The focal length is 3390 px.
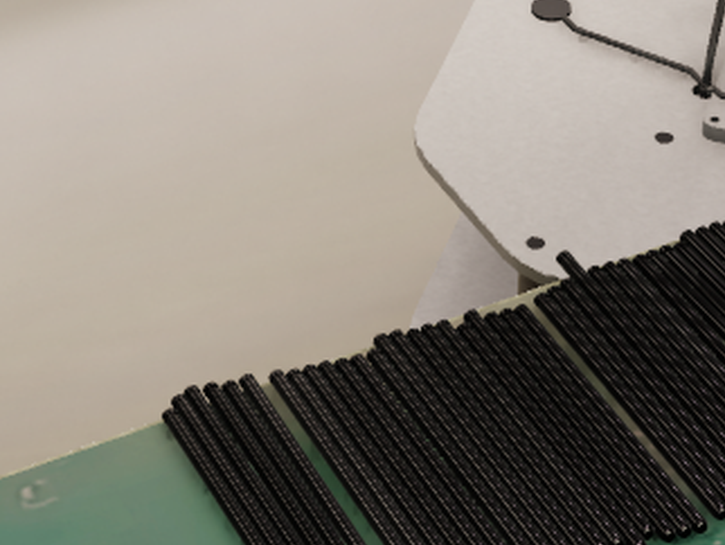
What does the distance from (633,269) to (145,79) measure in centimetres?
136.5

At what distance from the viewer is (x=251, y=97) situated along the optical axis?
9.794 feet

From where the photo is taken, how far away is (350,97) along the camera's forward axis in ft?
9.80

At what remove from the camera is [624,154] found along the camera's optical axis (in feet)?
7.34

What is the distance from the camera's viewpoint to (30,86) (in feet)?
9.83

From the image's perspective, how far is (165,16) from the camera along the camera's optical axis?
3.08 m

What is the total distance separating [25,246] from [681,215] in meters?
0.80

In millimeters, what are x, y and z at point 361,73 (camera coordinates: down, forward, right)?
(-177, 3015, -1)

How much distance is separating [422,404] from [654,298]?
0.14 meters

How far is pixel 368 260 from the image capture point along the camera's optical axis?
281.2 centimetres

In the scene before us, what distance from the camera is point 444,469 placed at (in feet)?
5.17

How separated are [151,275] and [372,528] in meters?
1.26

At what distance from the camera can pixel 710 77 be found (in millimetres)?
2286

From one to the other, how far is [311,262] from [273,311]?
71 millimetres

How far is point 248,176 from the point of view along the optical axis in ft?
9.51

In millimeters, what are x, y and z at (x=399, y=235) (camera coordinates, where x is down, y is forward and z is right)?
(-31, 2838, 31)

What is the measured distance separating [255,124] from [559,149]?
0.75 meters

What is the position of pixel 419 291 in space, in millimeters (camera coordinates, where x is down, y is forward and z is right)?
(16, 2781, 47)
